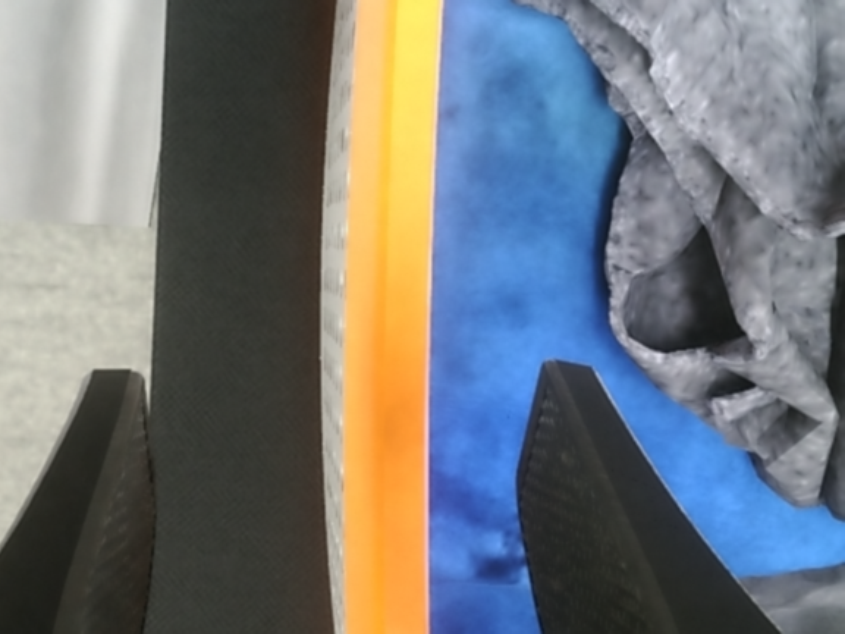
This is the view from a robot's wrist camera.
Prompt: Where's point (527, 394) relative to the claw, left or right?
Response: right

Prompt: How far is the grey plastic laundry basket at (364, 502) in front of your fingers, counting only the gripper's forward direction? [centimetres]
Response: 0.7 centimetres

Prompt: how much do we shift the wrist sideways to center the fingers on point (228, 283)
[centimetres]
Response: left 2.2 centimetres

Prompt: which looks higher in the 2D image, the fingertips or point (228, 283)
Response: point (228, 283)

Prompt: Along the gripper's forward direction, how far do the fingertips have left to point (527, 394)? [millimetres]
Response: 87 millimetres

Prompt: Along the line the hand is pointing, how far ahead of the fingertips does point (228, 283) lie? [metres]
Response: 0.165 metres

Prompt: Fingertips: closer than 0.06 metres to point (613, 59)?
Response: no

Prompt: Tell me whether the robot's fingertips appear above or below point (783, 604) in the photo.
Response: above

